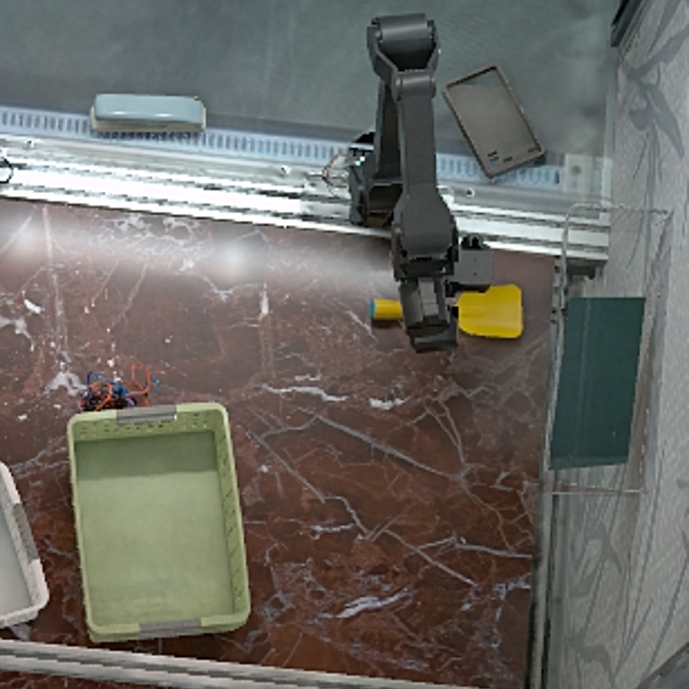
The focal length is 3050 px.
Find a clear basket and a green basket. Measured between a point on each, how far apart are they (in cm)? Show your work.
Clear basket: at (609, 267), depth ~ 381.6 cm
Green basket: at (180, 520), depth ~ 401.6 cm
Offset across the image ~ 61.1 cm
Depth offset = 401.6 - 381.6 = 20.0 cm
Total distance = sqrt(offset across the image**2 + depth offset**2) = sqrt(61.1**2 + 20.0**2) = 64.3 cm
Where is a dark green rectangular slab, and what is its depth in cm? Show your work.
Position in the image: (600, 399)
Edges: (587, 467), (606, 297)
Apparent size = sqrt((606 - 587)**2 + (467 - 297)**2) = 171 px
Actual size ~ 21.7 cm
Depth = focal length * actual size / apparent size = 3050 * 21.7 / 171 = 387.0 cm
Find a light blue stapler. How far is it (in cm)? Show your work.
Position in the image: (191, 119)
Edges: (89, 112), (205, 112)
Apparent size = 205 - 89 = 116 px
Actual size ~ 16.0 cm
Depth = focal length * actual size / apparent size = 3050 * 16.0 / 116 = 420.7 cm
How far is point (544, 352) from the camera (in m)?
4.12
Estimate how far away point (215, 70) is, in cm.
421.4
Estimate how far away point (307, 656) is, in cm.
400.5
